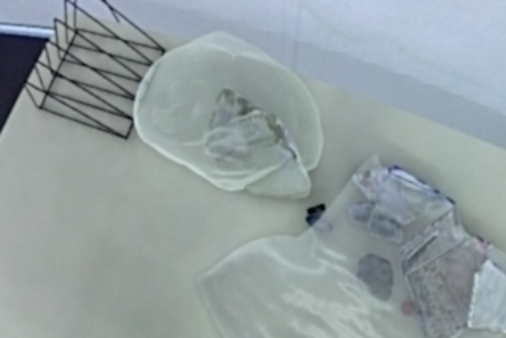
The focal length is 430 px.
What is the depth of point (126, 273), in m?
0.609
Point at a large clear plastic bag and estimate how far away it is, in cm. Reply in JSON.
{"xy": [371, 316], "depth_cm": 49.5}
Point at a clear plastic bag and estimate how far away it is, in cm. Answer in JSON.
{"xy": [207, 109], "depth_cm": 48.3}
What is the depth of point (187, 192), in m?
0.614
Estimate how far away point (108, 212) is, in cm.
63.0
